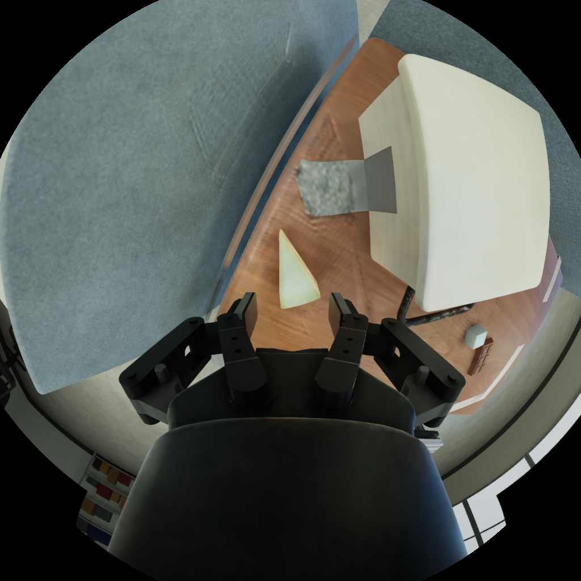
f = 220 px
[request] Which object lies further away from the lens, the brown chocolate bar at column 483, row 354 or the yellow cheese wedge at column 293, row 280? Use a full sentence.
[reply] Between the brown chocolate bar at column 483, row 354 and the yellow cheese wedge at column 293, row 280, the greater distance from the camera belongs to the brown chocolate bar.
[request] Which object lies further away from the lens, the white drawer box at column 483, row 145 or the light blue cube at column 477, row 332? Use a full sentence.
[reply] Between the white drawer box at column 483, row 145 and the light blue cube at column 477, row 332, the greater distance from the camera belongs to the light blue cube.
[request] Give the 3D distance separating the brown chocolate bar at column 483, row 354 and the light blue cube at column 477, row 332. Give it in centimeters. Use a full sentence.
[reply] The direct distance between the brown chocolate bar at column 483, row 354 and the light blue cube at column 477, row 332 works out to 6.9 centimeters.
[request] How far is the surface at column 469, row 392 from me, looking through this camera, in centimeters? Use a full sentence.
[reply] The camera sees the surface at column 469, row 392 at a depth of 29.4 centimeters.
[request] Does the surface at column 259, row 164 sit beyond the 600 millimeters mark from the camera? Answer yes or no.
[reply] no
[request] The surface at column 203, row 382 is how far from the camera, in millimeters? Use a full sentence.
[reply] From the viewpoint of this photo, the surface at column 203, row 382 is 69 millimeters away.
